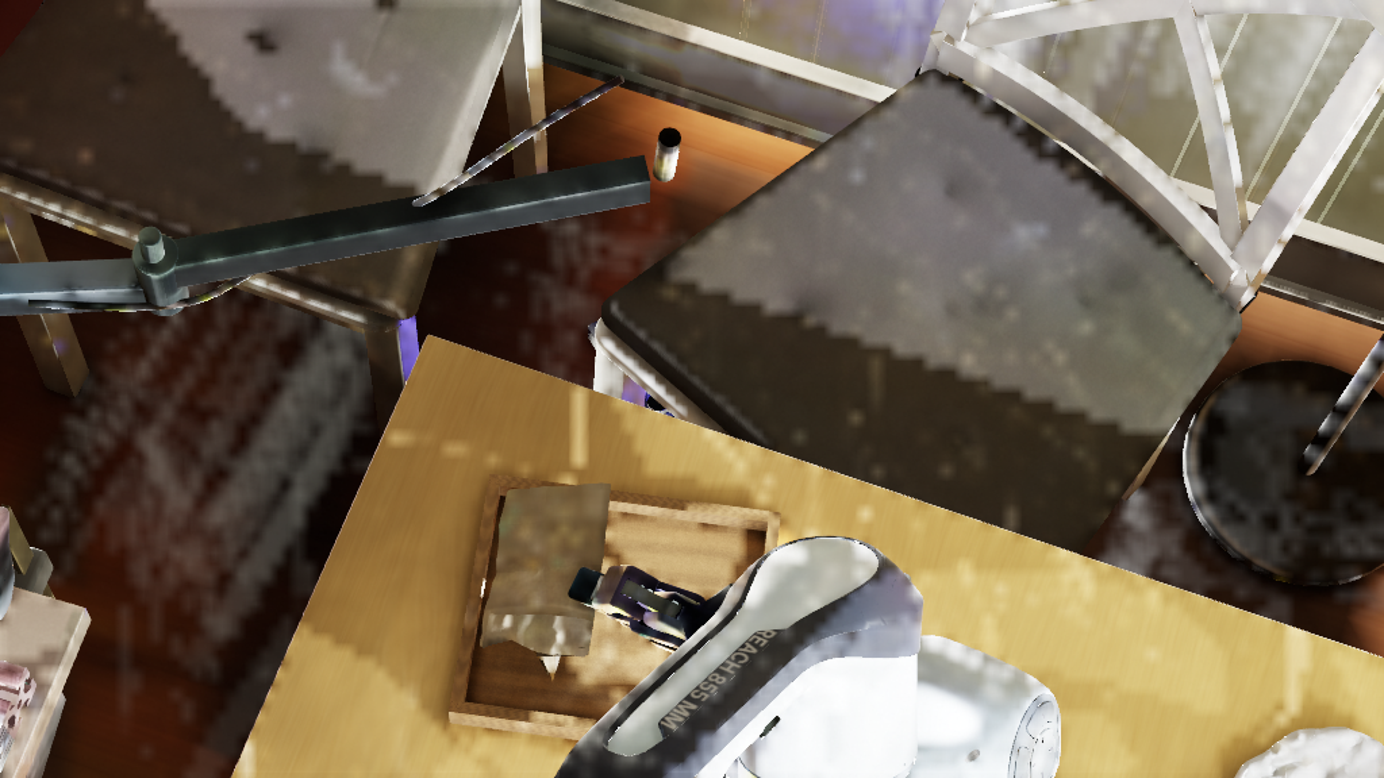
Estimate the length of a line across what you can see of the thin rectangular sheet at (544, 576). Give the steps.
Physical size ≈ 10.9 cm
Endpoints: (533, 650), (559, 486)
Size in pixels = √((559 - 533)² + (650 - 486)²) = 166 px
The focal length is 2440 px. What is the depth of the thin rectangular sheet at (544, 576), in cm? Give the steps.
Distance from the camera = focal length × physical size / size in pixels = 2440 × 10.9 / 166 = 160.2 cm
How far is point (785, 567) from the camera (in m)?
1.260
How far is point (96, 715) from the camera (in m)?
2.359
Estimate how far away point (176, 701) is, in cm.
236.8
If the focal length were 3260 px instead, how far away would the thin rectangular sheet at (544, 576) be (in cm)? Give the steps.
Distance from the camera = focal length × physical size / size in pixels = 3260 × 10.9 / 166 = 214.1 cm
